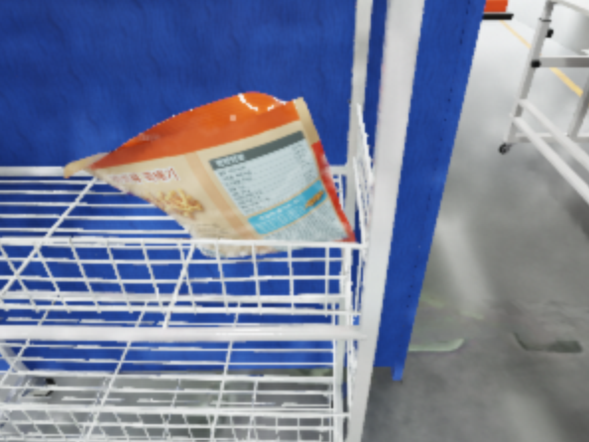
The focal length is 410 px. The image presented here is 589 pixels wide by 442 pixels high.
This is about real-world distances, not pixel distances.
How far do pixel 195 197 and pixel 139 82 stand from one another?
1.112 ft

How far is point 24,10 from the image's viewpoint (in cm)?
49.0

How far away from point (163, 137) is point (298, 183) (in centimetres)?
9.2

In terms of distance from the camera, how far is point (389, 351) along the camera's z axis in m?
0.914

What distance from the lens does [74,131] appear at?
0.589 metres

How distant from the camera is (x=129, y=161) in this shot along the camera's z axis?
10.40 inches

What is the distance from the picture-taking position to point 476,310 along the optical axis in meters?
1.136

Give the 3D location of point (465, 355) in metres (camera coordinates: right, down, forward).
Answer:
(0.432, 0.339, 1.028)

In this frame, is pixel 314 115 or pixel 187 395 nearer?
pixel 314 115

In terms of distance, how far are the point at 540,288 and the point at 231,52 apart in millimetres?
1130

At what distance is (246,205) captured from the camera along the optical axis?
0.941ft

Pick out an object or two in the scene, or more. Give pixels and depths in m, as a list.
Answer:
- snack bag [209, 151]: 0.251 m
- snack rack [405, 12]: 0.187 m

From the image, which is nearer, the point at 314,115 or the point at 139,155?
the point at 139,155

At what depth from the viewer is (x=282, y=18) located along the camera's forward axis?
48.6 cm

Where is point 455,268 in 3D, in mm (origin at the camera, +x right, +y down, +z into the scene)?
(503, 146, 1263)

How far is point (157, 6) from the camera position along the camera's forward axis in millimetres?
483

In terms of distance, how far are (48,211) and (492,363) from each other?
3.341 ft

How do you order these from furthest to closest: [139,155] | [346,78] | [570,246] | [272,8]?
[570,246]
[346,78]
[272,8]
[139,155]
